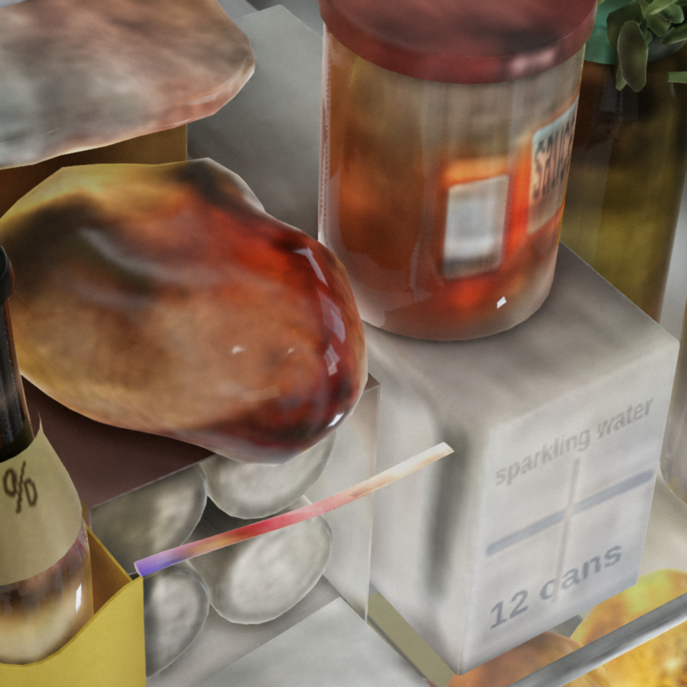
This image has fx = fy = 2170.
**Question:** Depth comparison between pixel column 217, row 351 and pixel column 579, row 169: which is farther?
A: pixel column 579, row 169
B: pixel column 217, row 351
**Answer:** A

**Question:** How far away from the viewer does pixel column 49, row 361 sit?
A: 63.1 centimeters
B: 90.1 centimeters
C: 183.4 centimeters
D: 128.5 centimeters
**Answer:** A

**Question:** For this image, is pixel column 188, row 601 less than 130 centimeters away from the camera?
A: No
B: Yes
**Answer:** B

